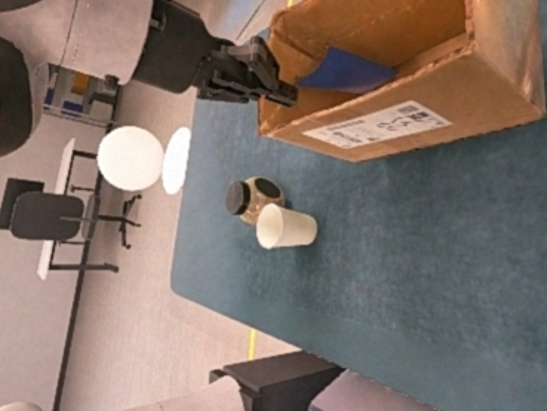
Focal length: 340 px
Prompt: At what distance from the camera does the white paper cup at [289, 224] appear?
Response: 55.3 cm

Prompt: Relative to the spot at pixel [113, 21], how far back does the spot at pixel [291, 40] sit?
Response: 14.5 cm

Prompt: Checking: how far is the spot at pixel [390, 137] from my camera right now?
Response: 34.4 cm

Prompt: Tell me the depth offset from the spot at pixel [448, 390] to the spot at pixel [378, 322].
Response: 8.5 cm

Prompt: Which one is farther, camera-wise: the spot at pixel [369, 49] or the spot at pixel [310, 245]?
Response: the spot at pixel [310, 245]

Prompt: Quick check: how far is the spot at pixel [448, 390] from the white paper cup at [289, 224]?
Response: 29.9 cm

Prompt: Distance of the spot at pixel [291, 40] relative to the spot at pixel [113, 21]?
Response: 21.0 cm

